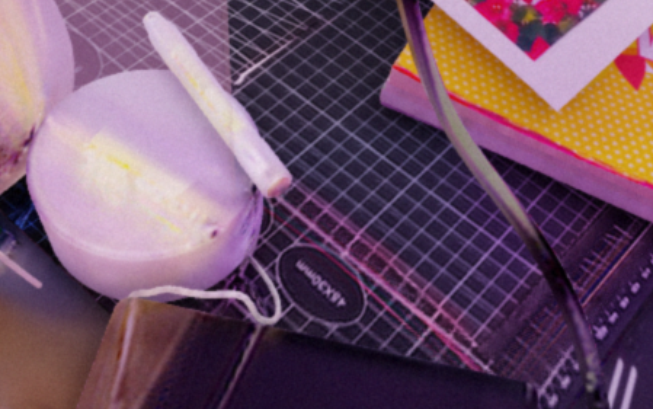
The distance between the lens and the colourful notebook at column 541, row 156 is 15.1 inches.
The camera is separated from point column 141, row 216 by 12.7 inches.
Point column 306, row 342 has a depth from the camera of 12.0 inches.
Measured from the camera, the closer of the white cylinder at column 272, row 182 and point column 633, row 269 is the white cylinder at column 272, row 182.
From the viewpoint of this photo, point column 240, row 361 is 11.8 inches away.
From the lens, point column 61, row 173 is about 13.0 inches away.
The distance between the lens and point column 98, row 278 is 13.2 inches.
